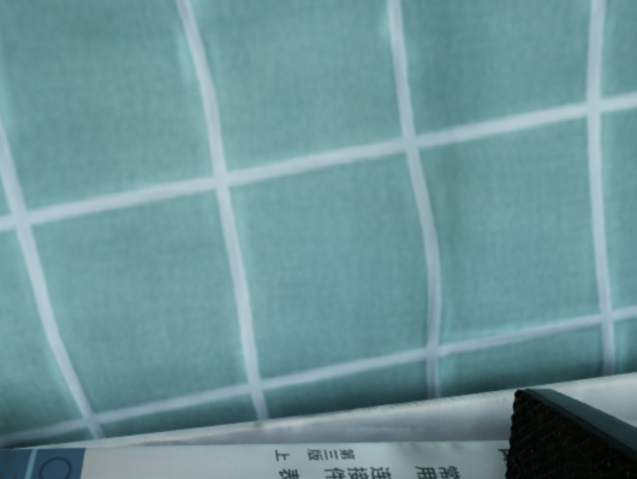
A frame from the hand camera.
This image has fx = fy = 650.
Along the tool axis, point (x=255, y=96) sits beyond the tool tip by 23 mm.
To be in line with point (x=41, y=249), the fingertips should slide 38 mm left.
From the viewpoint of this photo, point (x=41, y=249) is 129 mm away.
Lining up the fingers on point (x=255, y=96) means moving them 5 mm right and 58 mm up.
